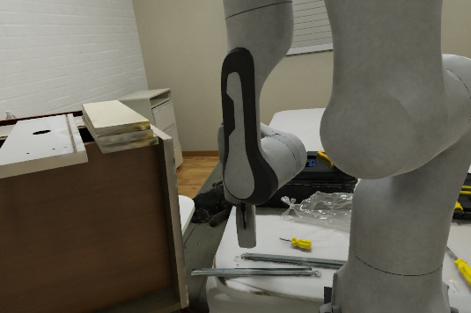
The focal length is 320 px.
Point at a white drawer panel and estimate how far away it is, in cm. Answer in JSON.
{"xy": [112, 148], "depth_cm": 43.7}
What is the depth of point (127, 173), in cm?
52.9
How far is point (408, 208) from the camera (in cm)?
37.0
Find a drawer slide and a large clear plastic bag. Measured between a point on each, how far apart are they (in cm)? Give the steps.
Drawer slide: pixel (319, 261), depth ≈ 77.7 cm
Large clear plastic bag: pixel (309, 211), depth ≈ 96.0 cm
Gap in the image plane ≈ 11.2 cm
Depth gap = 96.0 - 77.7 = 18.3 cm
Straight-line distance = sqrt(gap in the image plane^2 + depth gap^2) = sqrt(11.2^2 + 18.3^2) = 21.5 cm
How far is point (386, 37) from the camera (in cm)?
30.5
